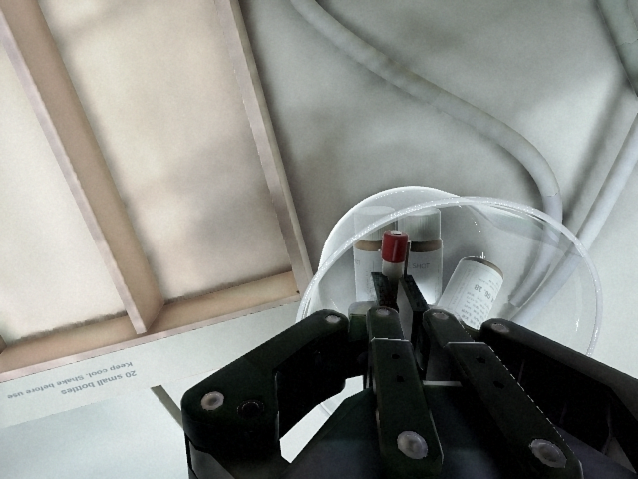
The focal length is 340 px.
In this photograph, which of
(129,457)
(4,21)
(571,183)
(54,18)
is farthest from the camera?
(129,457)

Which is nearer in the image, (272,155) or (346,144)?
(272,155)

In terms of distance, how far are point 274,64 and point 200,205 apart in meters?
0.082

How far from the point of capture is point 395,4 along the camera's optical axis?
15.9 centimetres

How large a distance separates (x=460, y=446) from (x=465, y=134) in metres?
0.151

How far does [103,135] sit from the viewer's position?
169 mm

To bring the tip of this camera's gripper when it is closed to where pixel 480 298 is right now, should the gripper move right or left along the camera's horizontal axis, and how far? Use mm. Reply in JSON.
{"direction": "right", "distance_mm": 46}

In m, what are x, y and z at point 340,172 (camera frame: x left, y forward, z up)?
(-0.012, 0.183, 0.036)

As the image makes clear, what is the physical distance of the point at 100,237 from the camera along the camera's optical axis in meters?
0.157

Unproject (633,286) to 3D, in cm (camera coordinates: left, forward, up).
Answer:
(-18.6, 20.0, -2.8)

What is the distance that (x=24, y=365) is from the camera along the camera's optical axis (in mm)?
171

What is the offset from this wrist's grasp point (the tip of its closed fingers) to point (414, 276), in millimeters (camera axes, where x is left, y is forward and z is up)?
(-15, 8, 7)

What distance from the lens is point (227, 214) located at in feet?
0.610

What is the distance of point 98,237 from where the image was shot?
6.19 inches

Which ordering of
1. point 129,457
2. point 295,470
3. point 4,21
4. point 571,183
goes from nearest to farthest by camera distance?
point 295,470 → point 4,21 → point 571,183 → point 129,457

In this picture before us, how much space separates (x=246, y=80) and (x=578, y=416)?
0.168m

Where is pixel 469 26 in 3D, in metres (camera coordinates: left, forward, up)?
(-0.072, 0.161, 0.102)

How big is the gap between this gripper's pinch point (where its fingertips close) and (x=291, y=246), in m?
0.053

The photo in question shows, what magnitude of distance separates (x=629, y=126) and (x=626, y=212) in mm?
46

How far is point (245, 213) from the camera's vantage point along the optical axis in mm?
187

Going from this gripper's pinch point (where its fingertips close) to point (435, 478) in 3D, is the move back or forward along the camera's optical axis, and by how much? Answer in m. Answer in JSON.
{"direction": "back", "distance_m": 0.105}

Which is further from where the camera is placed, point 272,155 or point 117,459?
point 117,459

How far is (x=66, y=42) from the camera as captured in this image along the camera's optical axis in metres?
0.157

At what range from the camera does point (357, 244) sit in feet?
0.574

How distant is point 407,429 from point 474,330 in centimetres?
6.6

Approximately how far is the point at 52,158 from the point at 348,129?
0.493 feet

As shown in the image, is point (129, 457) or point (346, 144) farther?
point (129, 457)
